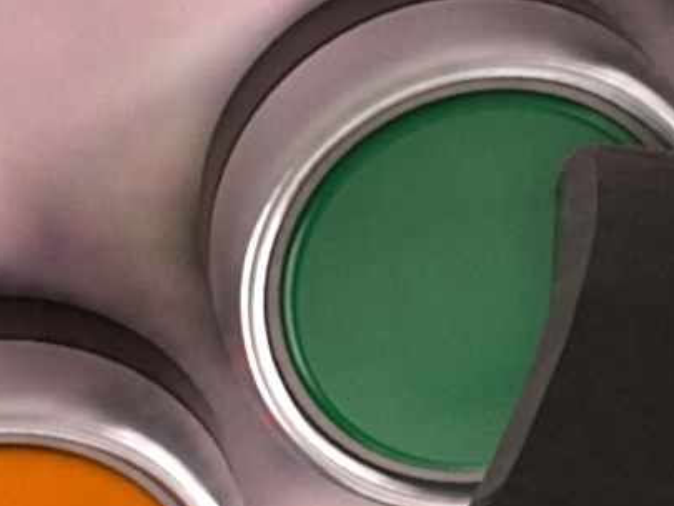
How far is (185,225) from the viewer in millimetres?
132

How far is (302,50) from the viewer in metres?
0.124

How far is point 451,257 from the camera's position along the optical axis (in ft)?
0.400

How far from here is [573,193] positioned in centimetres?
10.1

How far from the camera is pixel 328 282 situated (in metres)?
0.121

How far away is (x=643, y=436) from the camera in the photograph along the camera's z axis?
0.078m

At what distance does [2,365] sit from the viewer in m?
0.124

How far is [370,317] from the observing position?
0.123m

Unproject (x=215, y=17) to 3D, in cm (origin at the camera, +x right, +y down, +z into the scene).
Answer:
(-0.6, -1.2, 12.7)

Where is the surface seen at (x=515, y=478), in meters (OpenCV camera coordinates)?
(0.005, 0.007, 0.075)

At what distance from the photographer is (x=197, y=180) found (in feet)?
0.429

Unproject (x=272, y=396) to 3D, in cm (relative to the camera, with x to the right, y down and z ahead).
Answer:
(-0.3, 0.7, 12.3)
